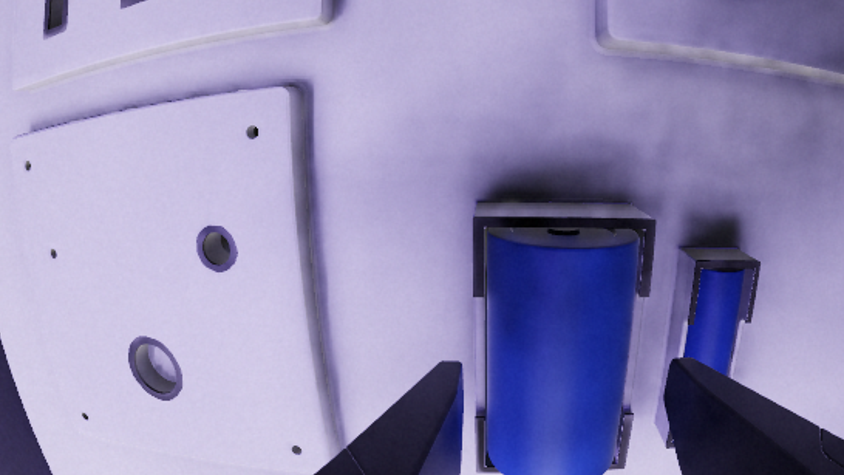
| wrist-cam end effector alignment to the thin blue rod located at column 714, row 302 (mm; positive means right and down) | +40, -6 |
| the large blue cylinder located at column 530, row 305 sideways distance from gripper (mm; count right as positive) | -7 |
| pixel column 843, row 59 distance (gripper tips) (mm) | 105 |
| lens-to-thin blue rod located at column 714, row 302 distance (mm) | 114 |
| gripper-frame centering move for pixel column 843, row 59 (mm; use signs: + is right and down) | +74, -69 |
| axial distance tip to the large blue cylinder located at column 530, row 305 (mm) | 8 |
